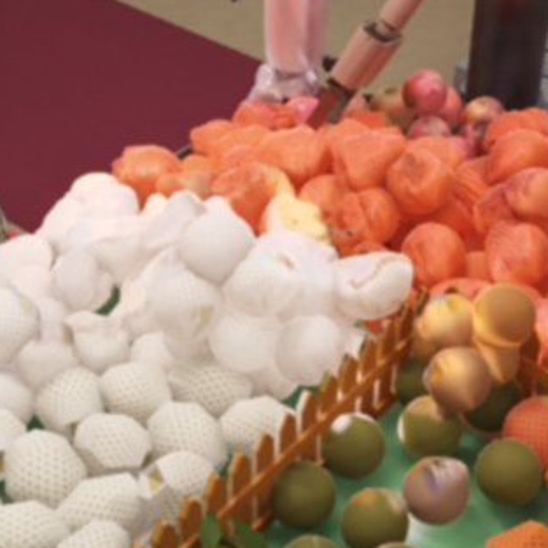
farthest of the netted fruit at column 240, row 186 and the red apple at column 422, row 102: the red apple
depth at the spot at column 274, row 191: 1.71 m
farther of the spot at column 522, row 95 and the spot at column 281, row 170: the spot at column 522, row 95
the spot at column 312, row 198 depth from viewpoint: 1.72 m
